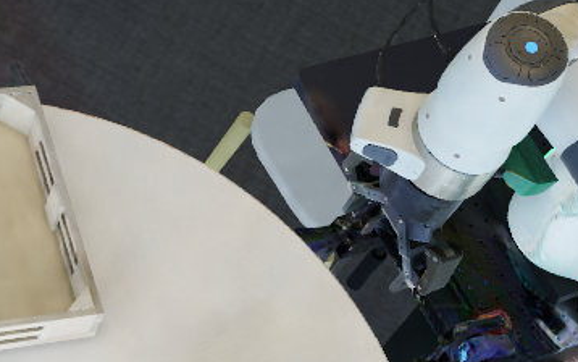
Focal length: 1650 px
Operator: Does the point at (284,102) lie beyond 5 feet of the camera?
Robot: yes
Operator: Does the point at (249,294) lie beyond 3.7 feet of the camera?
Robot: yes
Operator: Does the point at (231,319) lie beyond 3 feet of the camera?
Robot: yes
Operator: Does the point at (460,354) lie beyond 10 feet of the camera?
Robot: no
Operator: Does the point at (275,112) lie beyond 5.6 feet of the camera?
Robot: yes
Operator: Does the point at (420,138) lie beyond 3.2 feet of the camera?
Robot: yes
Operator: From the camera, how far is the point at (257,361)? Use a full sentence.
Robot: The point at (257,361) is at a depth of 6.1 feet.
